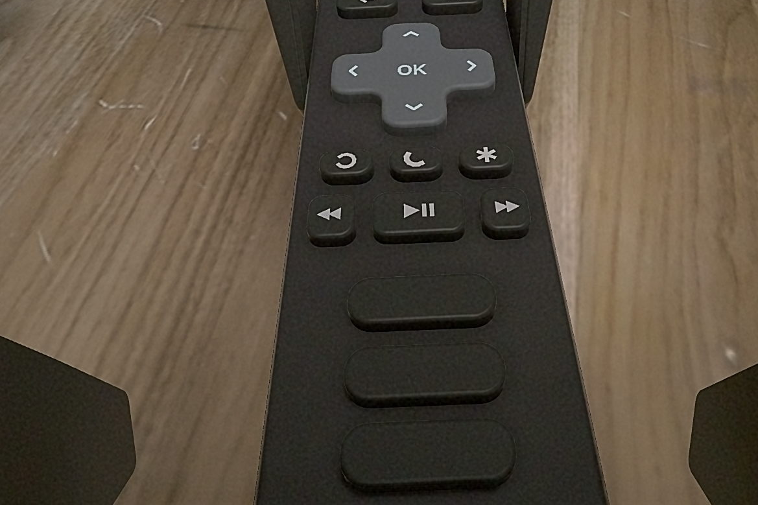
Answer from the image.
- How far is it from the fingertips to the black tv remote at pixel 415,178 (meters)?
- 0.036 metres
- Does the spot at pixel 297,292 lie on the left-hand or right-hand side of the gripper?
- Left
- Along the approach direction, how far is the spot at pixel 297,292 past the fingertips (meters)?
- 0.007 metres
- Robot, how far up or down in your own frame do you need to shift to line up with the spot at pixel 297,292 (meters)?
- Up by 0.016 metres
